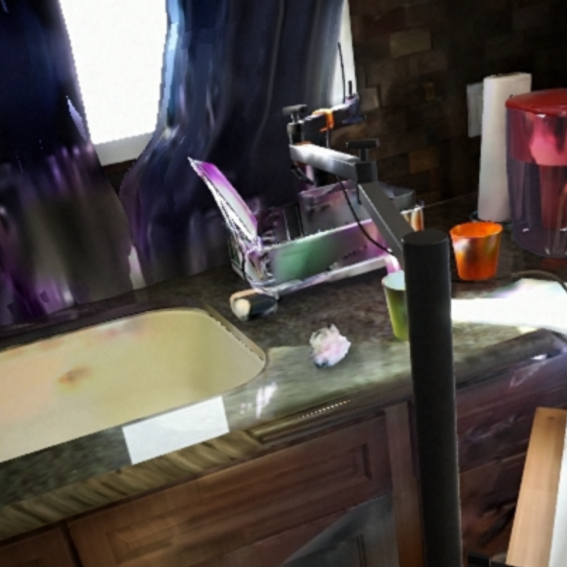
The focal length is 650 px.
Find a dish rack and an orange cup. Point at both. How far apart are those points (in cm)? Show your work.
Dish rack: at (316, 249), depth ≈ 111.3 cm
Orange cup: at (487, 238), depth ≈ 105.3 cm
Gap in the image plane ≈ 27.1 cm
Depth gap = 111.3 − 105.3 = 6.0 cm
Total distance = √(gap in the image plane² + depth gap²) = √(27.1² + 6.0²) = 27.8 cm
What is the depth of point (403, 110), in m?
1.415
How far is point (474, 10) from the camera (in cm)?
138.7
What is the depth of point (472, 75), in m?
1.438
